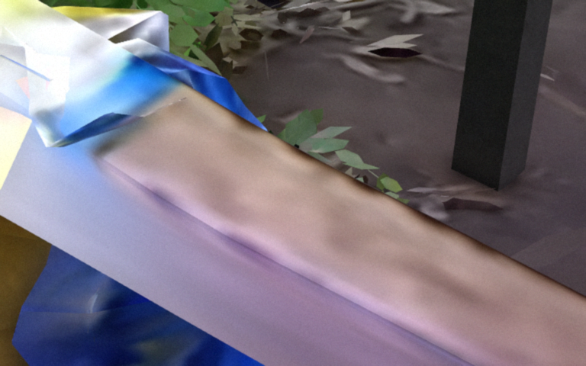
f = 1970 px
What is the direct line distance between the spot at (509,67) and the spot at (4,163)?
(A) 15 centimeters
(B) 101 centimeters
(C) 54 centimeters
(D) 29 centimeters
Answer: (B)
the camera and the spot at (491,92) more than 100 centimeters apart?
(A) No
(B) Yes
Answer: (B)
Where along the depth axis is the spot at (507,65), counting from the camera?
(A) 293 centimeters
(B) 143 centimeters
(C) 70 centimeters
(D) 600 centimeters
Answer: (B)
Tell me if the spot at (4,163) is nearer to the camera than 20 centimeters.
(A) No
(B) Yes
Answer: (A)
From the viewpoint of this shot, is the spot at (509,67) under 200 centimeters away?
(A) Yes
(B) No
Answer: (A)
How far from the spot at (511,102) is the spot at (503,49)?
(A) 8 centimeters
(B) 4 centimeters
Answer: (B)
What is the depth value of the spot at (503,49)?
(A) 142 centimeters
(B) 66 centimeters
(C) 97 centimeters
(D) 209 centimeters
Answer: (A)
